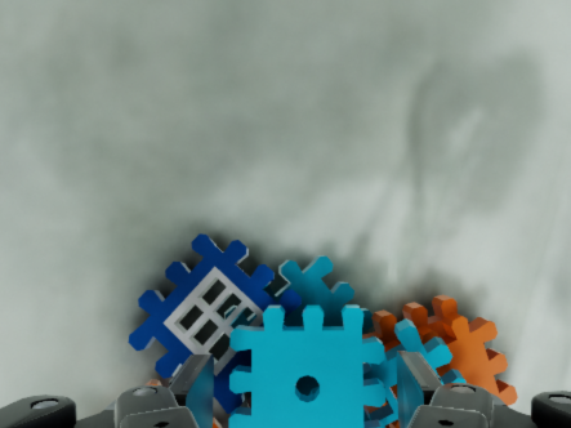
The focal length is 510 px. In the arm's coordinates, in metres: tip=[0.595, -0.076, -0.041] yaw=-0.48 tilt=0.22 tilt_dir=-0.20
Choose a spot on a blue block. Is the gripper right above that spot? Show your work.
Blue block: pixel (166, 319)
Where the gripper would land: (291, 367)
Offset right in the image ≈ -0.042 m
Offset up in the image ≈ 0.018 m
Image right, in the arm's axes = (cos(yaw), sin(yaw)) = (cos(-0.48), sin(-0.48)) = (0.887, -0.462)
Image up, in the arm's axes = (-sin(yaw), cos(yaw)) = (0.462, 0.887)
Move = offset right * image right + offset up * image up = -0.042 * (0.887, -0.462) + 0.018 * (0.462, 0.887) = (-0.029, 0.035) m
Goal = tip + move = (0.595, -0.076) + (-0.029, 0.035) = (0.566, -0.041) m
Length of the move = sqrt((-0.029)^2 + 0.035^2) = 0.045 m
Lined up (within 0.02 m)? 0.045 >= 0.02, so no
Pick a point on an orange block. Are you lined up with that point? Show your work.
Orange block: pixel (442, 303)
Where the gripper would land: (291, 367)
Offset right in the image ≈ 0.055 m
Offset up in the image ≈ 0.021 m
Image right, in the arm's axes = (cos(yaw), sin(yaw)) = (cos(-0.48), sin(-0.48)) = (0.887, -0.462)
Image up, in the arm's axes = (-sin(yaw), cos(yaw)) = (0.462, 0.887)
Move = offset right * image right + offset up * image up = 0.055 * (0.887, -0.462) + 0.021 * (0.462, 0.887) = (0.058, -0.007) m
Goal = tip + move = (0.595, -0.076) + (0.058, -0.007) = (0.653, -0.083) m
Length of the move = sqrt(0.058^2 + (-0.007)^2) = 0.058 m
Lined up (within 0.02 m)? 0.058 >= 0.02, so no
